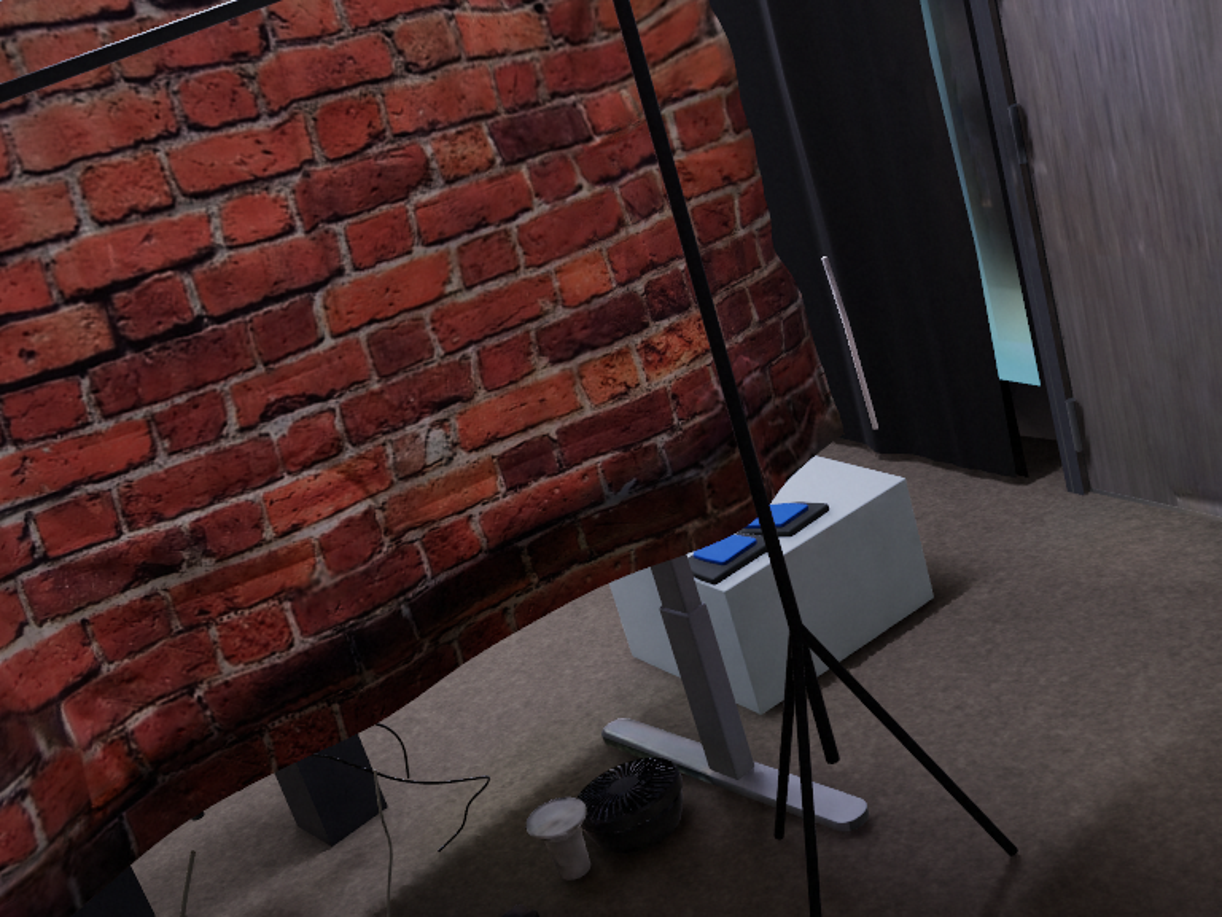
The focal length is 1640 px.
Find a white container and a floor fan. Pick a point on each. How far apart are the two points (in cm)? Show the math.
White container: at (570, 863), depth: about 291.2 cm
Floor fan: at (619, 817), depth: about 290.8 cm
Difference in the image plane: about 12.1 cm
Depth difference = 291.2 - 290.8 = 0.4 cm
Distance = sqrt(difference in the image plane^2 + depth difference^2) = sqrt(12.1^2 + 0.4^2) = 12.1 cm
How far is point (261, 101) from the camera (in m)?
1.89
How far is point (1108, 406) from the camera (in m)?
3.52
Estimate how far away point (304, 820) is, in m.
3.30
